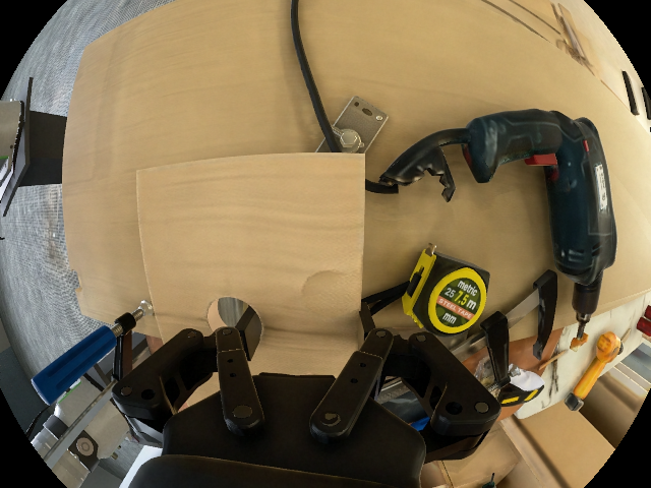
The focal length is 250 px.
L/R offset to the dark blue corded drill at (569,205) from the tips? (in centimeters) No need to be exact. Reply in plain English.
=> The TCP must translate sideways to align with the dark blue corded drill at (569,205), by 25 centimeters right.
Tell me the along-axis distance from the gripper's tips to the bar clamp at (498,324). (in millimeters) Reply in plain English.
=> The bar clamp at (498,324) lies ahead of the gripper tips, along the gripper axis, by 38 millimeters.
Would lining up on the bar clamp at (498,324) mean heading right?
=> yes
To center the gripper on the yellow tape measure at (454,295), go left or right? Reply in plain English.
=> With the gripper as reference, the yellow tape measure at (454,295) sits to the right.
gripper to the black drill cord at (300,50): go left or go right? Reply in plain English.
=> From the hand's current position, the black drill cord at (300,50) is to the left.
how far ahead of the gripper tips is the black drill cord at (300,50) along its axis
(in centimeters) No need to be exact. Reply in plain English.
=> The axial distance from the jaws to the black drill cord at (300,50) is 4 centimeters.
